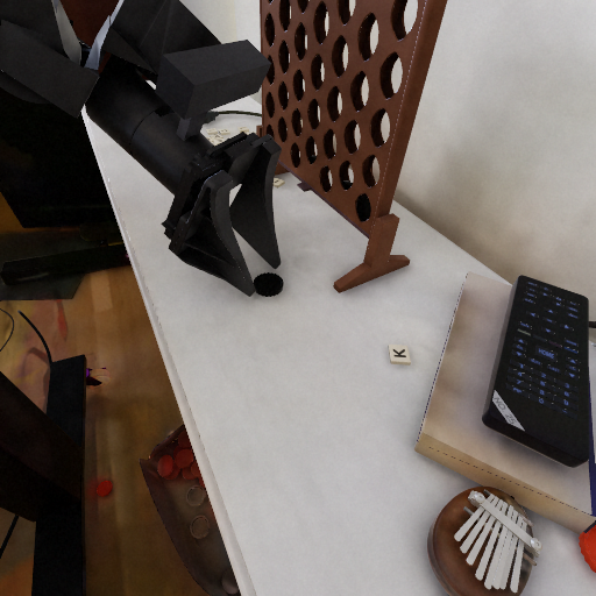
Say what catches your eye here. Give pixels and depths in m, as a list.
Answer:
- black circular disc [274, 281]: 0.361 m
- black remote [554, 333]: 0.262 m
- brown kalimba [467, 539]: 0.190 m
- brown game rack [411, 52]: 0.243 m

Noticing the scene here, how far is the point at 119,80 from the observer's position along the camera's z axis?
274 mm

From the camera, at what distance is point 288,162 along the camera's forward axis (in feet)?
1.466

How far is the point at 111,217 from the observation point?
53.23 inches

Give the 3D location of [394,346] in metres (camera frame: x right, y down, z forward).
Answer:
(0.086, 0.043, 0.307)

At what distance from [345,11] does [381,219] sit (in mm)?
180

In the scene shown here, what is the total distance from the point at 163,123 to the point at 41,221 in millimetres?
1377

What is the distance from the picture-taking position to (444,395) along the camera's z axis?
248 mm

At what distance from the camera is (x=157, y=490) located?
0.577 metres

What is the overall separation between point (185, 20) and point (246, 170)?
0.112 meters

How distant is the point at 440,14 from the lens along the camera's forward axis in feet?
0.744

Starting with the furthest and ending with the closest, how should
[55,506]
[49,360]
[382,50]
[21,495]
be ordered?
1. [49,360]
2. [55,506]
3. [21,495]
4. [382,50]

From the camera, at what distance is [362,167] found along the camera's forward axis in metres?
0.328

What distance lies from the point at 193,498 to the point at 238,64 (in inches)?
24.46

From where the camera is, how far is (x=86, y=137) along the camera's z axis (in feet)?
3.740

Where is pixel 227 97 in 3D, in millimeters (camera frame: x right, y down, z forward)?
(-51, -145, 248)

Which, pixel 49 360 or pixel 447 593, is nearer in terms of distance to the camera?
pixel 447 593

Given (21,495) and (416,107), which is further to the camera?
(21,495)
